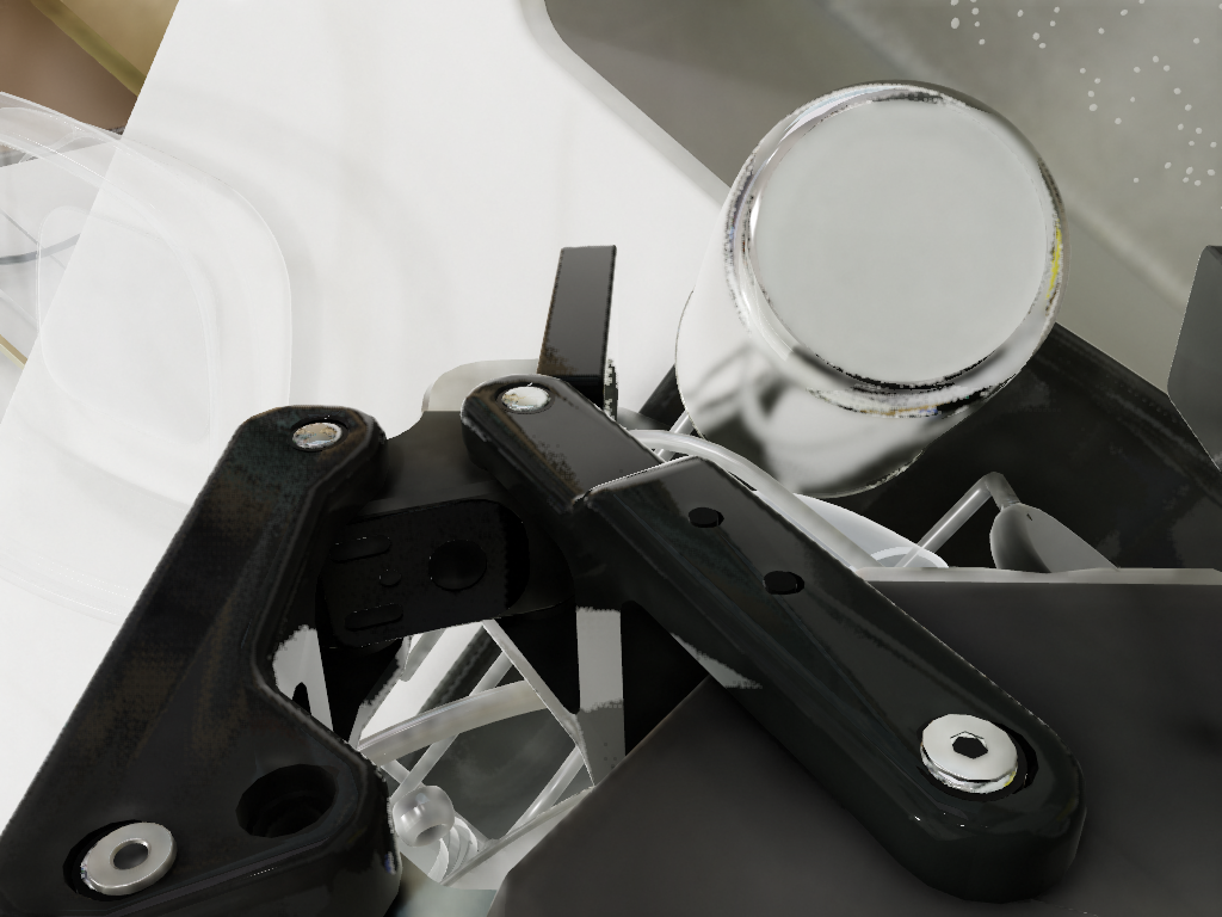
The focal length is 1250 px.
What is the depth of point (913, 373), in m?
0.19
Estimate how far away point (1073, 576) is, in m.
0.10
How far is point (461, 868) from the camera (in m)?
0.27
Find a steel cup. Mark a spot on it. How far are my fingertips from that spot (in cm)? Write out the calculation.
Where the fingertips would meet: pixel (885, 288), depth ≈ 16.8 cm
Steel cup: pixel (892, 263), depth ≈ 19.6 cm
Ahead = object depth - fingertip depth = 19.6 - 16.8 = 2.8 cm
Right of the fingertips ≈ 0.7 cm
Down from the fingertips ≈ -0.8 cm
Distance = sqrt(ahead^2 + right^2 + down^2) = sqrt(2.8^2 + 0.7^2 + (-0.8)^2) = 3.0 cm
